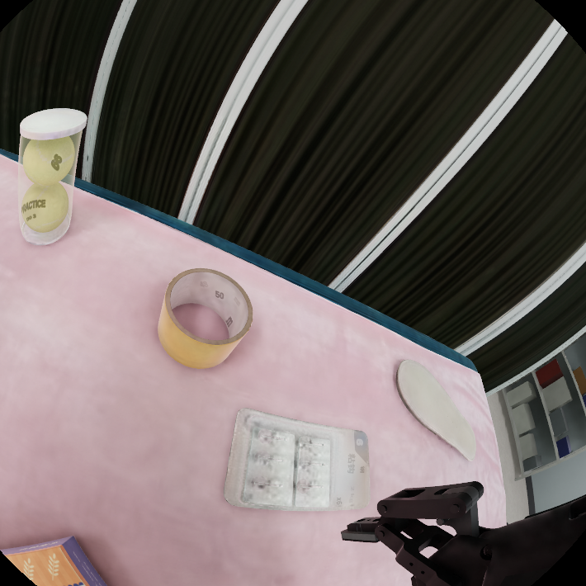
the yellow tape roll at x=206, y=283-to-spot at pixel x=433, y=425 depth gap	8.6 centimetres
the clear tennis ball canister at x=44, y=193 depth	17.3 centimetres
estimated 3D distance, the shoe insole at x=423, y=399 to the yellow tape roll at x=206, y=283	37.6 centimetres
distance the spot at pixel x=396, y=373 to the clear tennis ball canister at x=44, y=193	53.5 centimetres
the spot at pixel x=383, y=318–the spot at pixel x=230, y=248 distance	30.3 centimetres
